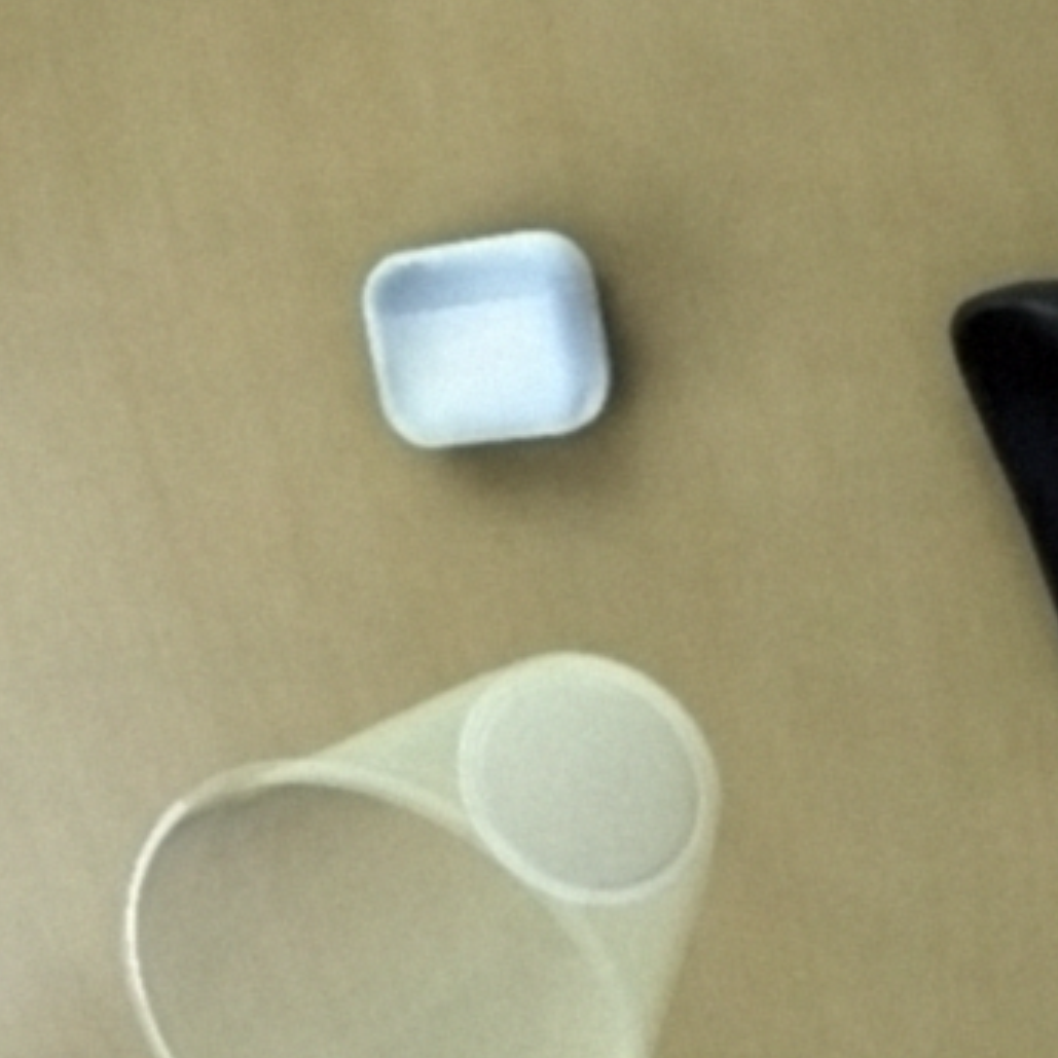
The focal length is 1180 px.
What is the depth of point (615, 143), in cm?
24.1
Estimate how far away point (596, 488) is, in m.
0.263
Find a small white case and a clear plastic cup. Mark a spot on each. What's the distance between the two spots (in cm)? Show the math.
Small white case: pixel (485, 356), depth ≈ 24.0 cm
Clear plastic cup: pixel (414, 976), depth ≈ 25.0 cm
Gap in the image plane ≈ 13.3 cm
Depth gap = 25.0 - 24.0 = 1.0 cm
Distance = √(gap in the image plane² + depth gap²) = √(13.3² + 1.0²) = 13.3 cm
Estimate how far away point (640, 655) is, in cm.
27.0
